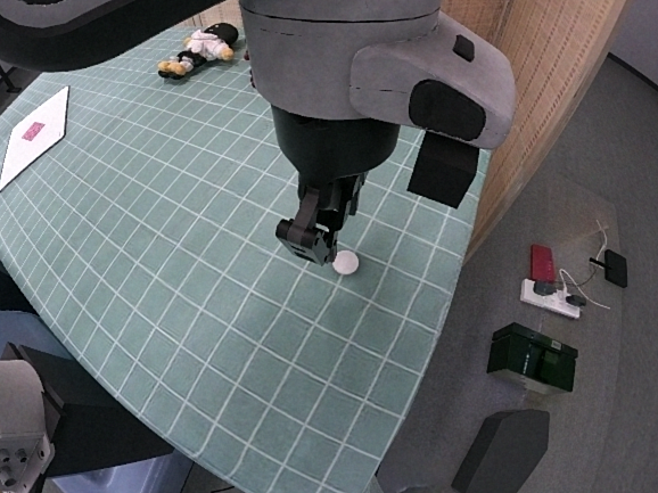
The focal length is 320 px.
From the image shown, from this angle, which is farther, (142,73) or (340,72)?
(142,73)

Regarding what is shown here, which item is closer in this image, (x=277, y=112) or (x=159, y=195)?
(x=277, y=112)

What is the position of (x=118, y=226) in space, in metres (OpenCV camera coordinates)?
(-0.295, -0.030, 0.379)

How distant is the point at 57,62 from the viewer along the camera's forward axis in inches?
2.17

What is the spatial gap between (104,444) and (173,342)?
0.969 feet

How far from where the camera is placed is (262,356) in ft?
0.993

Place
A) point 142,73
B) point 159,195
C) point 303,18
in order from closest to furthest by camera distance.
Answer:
point 303,18 → point 159,195 → point 142,73

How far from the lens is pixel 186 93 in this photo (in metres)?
0.508

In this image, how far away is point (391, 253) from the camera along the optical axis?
35.3 cm

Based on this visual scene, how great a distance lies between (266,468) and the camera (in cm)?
25.1

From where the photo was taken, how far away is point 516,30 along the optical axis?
590 millimetres

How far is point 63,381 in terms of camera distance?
1.035 feet

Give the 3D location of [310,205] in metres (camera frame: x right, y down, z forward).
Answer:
(-0.011, -0.024, 0.189)

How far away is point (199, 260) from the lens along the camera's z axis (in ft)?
1.158

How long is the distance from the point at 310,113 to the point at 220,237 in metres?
0.273

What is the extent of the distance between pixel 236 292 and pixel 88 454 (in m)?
0.387

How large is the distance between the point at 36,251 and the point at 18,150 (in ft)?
1.284
